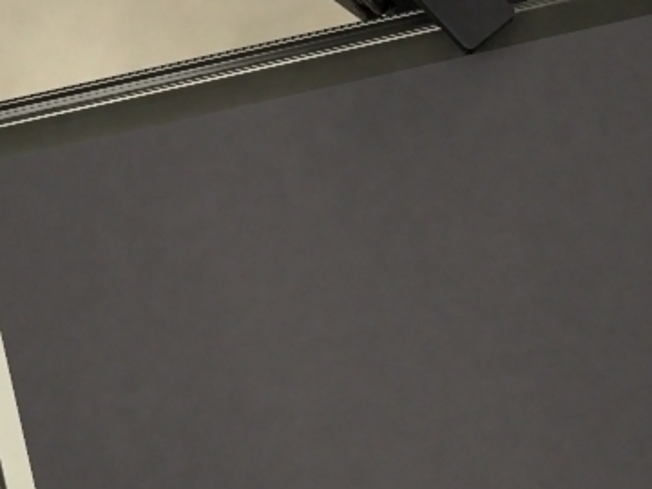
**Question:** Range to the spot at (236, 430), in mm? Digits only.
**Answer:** 736

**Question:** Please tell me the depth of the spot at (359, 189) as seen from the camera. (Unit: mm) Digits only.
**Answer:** 757

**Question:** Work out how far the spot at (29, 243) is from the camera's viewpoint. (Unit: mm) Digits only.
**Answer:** 748

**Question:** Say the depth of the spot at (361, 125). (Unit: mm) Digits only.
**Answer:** 762

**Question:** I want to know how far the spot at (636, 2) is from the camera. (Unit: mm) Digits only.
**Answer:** 777

